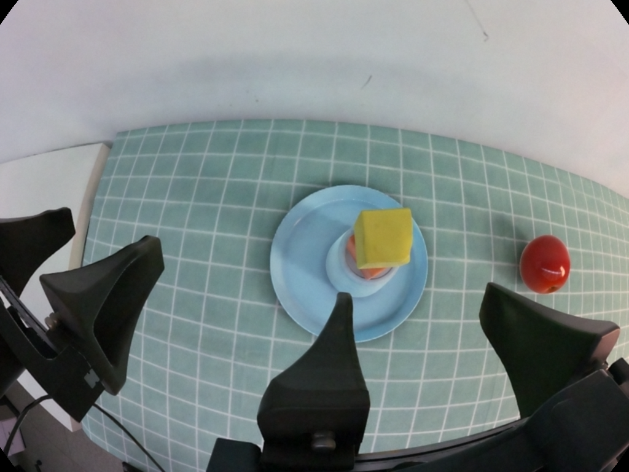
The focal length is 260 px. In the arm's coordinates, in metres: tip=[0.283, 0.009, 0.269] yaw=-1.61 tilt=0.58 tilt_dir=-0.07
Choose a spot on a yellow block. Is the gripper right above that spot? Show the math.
Yellow block: at (376, 232)
Spot straight below the gripper: (363, 298)
Offset right in the image ~ -0.014 m (measured in the arm's xy plane; from this camera angle, the point appears right of the landing spot)
Offset up in the image ~ 0.042 m
Image right, in the arm's axes = (cos(yaw), sin(yaw)) = (cos(-1.61), sin(-1.61)) = (-0.039, -0.999)
Image up, in the arm's axes = (-sin(yaw), cos(yaw)) = (0.999, -0.039)
Move = offset right * image right + offset up * image up = -0.014 * (-0.039, -0.999) + 0.042 * (0.999, -0.039) = (0.043, 0.012) m
New position = tip + move = (0.283, 0.009) + (0.043, 0.012) = (0.326, 0.021) m
Distance to move = sqrt(0.043**2 + 0.012**2) = 0.045 m
Lined up (within 0.02 m)? 0.045 >= 0.02, so no
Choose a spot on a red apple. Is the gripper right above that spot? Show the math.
Red apple: at (539, 253)
Spot straight below the gripper: (363, 298)
Offset right in the image ~ 0.230 m
Offset up in the image ~ 0.038 m
Image right, in the arm's axes = (cos(yaw), sin(yaw)) = (cos(-1.61), sin(-1.61)) = (-0.039, -0.999)
Image up, in the arm's axes = (-sin(yaw), cos(yaw)) = (0.999, -0.039)
Move = offset right * image right + offset up * image up = 0.230 * (-0.039, -0.999) + 0.038 * (0.999, -0.039) = (0.029, -0.231) m
New position = tip + move = (0.283, 0.009) + (0.029, -0.231) = (0.312, -0.222) m
Distance to move = sqrt(0.029**2 + (-0.231)**2) = 0.233 m
Lined up (within 0.02 m)? 0.233 >= 0.02, so no
